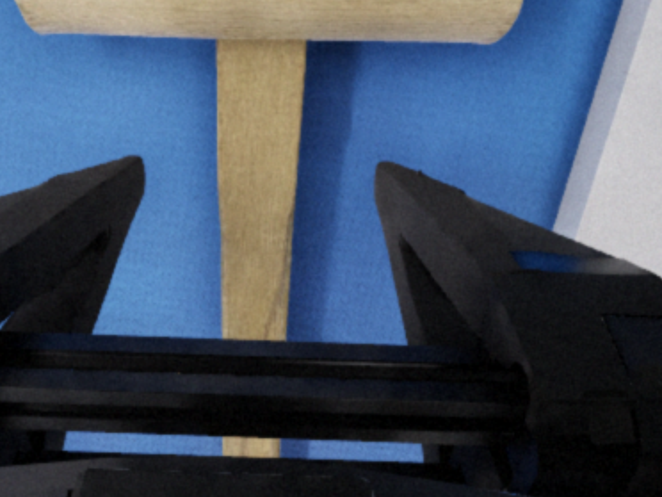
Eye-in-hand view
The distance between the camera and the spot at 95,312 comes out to one hundred thirty-six millimetres.
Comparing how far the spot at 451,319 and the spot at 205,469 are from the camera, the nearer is the spot at 205,469.
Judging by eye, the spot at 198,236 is two hundred four millimetres from the camera.
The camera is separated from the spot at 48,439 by one hundred nineteen millimetres.
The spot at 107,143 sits one hundred ninety-one millimetres from the camera.
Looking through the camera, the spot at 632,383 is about eighty-three millimetres away.
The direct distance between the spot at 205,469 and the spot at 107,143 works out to one hundred fifty-one millimetres.
